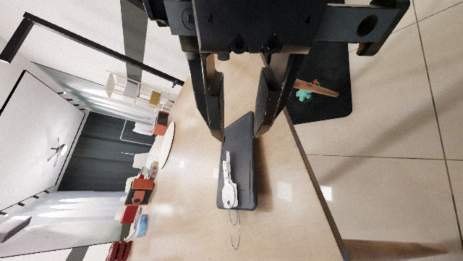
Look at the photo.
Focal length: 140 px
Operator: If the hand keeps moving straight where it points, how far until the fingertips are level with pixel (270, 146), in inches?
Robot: 0.9 inches
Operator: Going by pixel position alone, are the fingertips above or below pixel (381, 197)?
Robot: above
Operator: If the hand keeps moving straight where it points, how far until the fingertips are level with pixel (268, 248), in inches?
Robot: 2.5 inches
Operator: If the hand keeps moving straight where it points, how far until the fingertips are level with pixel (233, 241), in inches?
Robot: 4.0 inches
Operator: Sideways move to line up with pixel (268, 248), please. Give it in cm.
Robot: right 2.4 centimetres
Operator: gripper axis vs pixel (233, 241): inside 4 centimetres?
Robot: no
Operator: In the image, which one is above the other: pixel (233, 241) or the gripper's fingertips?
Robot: the gripper's fingertips
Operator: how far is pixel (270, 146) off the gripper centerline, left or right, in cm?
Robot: right 3.3 centimetres
